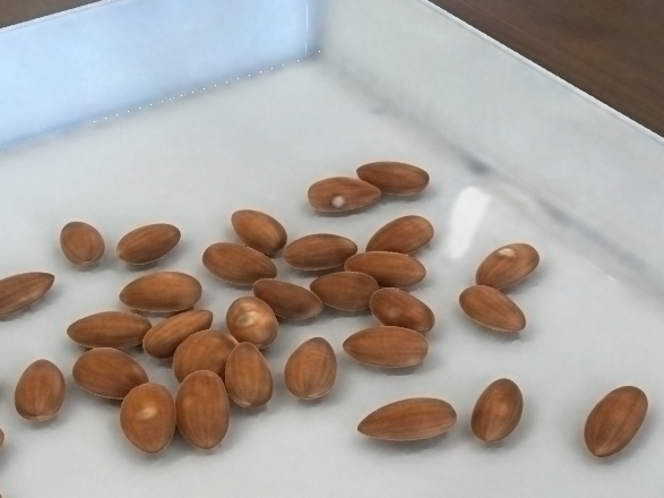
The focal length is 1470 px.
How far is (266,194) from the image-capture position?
419 millimetres

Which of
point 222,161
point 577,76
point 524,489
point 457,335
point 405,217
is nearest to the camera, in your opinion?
point 524,489

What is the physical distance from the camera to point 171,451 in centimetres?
32.9

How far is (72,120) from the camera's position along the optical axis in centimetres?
45.6

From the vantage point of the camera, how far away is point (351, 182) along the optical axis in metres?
0.41

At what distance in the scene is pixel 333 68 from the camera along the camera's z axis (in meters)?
0.48

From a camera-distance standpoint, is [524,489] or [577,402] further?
[577,402]

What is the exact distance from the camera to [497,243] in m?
0.39

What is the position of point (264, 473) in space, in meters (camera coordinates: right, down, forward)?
(-0.015, 0.049, 0.321)

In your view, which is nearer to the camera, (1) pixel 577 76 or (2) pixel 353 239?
(2) pixel 353 239

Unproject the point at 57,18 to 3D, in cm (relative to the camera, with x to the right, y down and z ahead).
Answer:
(-8.4, -7.0, 44.9)

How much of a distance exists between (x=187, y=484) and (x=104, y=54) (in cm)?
18.2

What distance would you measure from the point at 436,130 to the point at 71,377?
144mm

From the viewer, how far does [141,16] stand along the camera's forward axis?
0.46 metres

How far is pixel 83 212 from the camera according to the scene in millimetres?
415

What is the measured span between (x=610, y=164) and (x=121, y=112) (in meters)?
0.16

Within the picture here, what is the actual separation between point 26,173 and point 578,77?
0.583 feet
